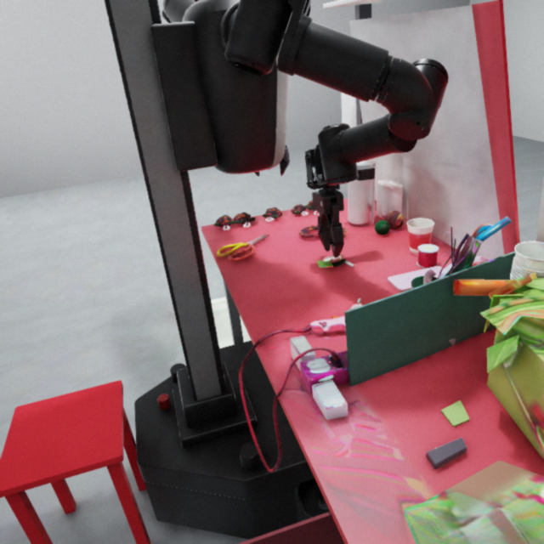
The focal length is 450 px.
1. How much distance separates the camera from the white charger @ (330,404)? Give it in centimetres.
The camera is 73.2 cm from the white charger @ (330,404).
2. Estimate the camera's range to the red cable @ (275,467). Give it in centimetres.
Around 86.8 cm.
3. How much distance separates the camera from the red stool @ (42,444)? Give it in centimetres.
Close to 113.1 cm.
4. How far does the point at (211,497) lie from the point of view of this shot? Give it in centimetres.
It's 121.9 cm away.
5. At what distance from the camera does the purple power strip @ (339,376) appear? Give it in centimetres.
The purple power strip @ (339,376) sits about 79.4 cm away.
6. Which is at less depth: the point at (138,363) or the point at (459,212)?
Looks like the point at (459,212).
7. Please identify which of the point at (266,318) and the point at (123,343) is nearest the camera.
That's the point at (266,318).
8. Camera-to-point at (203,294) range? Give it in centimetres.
Roughly 112.7 cm.
